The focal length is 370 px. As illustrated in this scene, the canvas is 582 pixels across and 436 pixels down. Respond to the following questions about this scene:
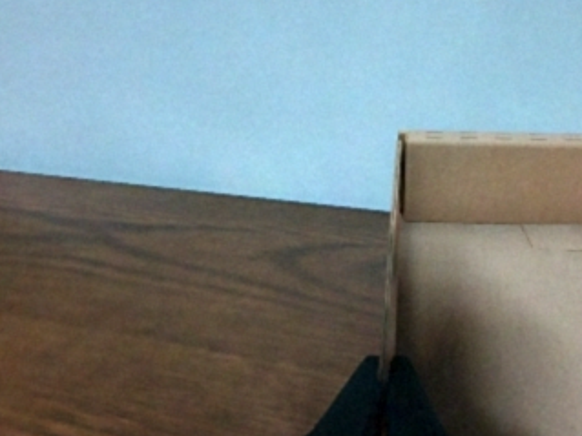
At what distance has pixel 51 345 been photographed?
1.061 feet

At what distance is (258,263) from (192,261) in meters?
0.061

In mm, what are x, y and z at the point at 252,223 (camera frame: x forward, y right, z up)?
(427, -29, -8)

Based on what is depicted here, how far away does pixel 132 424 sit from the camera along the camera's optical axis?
25.4 centimetres

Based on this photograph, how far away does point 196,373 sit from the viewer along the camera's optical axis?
10.87 inches

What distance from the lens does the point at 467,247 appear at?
121mm

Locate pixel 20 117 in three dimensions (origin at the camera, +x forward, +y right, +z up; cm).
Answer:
(54.4, -28.8, 11.3)

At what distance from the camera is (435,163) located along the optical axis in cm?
11.1

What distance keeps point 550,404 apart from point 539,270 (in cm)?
4.4

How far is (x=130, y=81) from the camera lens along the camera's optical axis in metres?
0.453

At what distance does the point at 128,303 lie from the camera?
0.349 m

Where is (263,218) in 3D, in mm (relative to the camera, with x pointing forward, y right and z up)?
(433, -18, -2)

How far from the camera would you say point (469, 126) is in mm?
324

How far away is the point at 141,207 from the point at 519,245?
43.9 centimetres

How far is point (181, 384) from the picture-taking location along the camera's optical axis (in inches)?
10.67

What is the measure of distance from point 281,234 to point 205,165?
13.7cm

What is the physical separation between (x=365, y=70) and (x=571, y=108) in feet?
0.623

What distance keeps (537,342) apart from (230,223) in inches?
14.22
